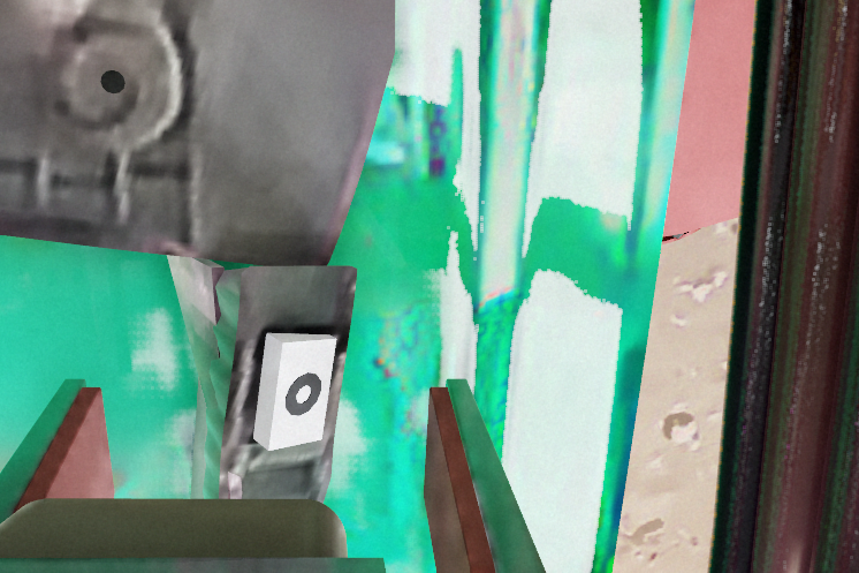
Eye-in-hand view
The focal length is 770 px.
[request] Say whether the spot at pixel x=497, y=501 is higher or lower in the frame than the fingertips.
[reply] lower
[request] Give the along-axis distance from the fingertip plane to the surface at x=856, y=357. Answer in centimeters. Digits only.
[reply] 0.7
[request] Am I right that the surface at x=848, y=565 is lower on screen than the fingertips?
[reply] yes
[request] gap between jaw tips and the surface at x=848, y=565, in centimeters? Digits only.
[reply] 11.9
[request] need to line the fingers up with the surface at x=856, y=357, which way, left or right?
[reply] right
